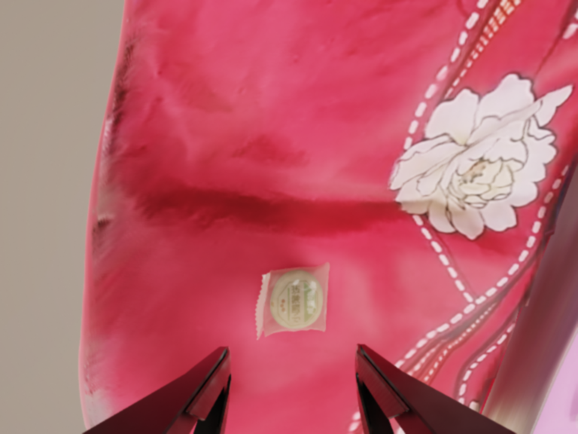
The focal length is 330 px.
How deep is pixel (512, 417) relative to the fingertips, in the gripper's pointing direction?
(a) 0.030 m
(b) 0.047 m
(b)
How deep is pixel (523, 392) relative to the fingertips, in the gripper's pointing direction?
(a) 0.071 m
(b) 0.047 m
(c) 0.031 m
(b)
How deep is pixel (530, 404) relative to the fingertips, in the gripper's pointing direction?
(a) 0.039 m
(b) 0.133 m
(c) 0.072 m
(a)
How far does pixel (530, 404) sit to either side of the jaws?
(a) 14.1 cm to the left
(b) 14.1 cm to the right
(b)
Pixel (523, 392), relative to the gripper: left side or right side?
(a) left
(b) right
(b)
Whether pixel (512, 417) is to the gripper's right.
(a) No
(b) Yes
(b)
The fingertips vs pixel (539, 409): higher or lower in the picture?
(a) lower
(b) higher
(b)
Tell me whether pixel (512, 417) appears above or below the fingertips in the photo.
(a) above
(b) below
(b)
